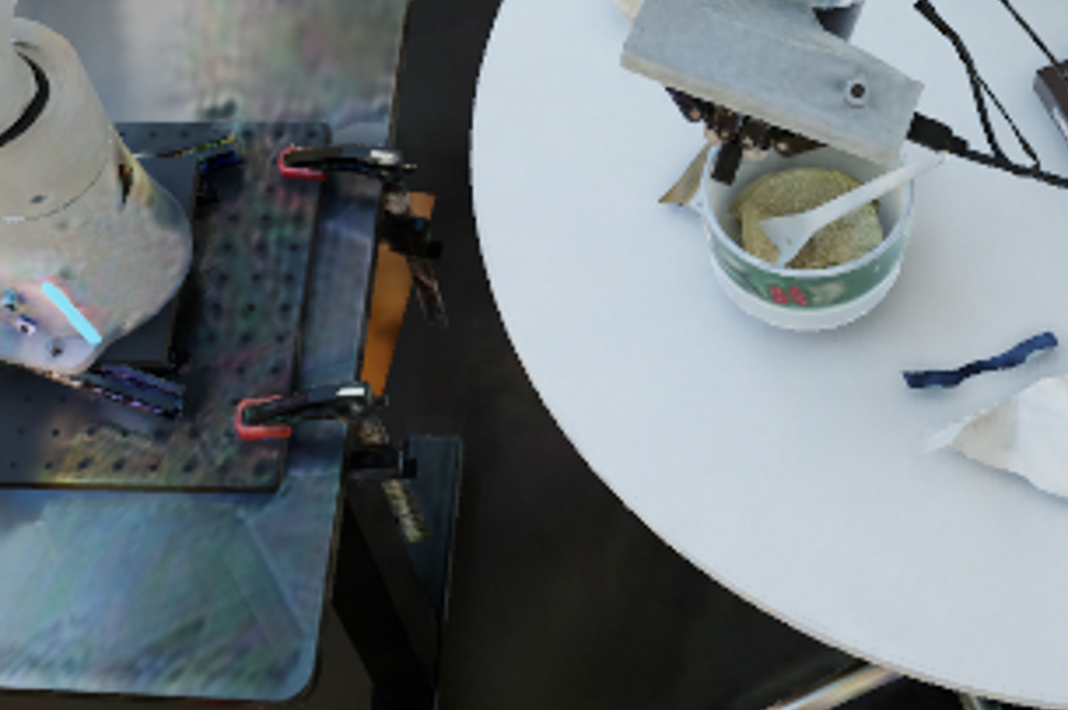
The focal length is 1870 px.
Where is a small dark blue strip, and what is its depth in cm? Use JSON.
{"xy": [936, 379], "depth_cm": 107.9}
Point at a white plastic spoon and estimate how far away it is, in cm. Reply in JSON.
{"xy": [814, 218], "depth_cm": 109.2}
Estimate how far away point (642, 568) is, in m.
2.150
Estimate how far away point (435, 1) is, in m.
2.653
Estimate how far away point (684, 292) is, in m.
1.142
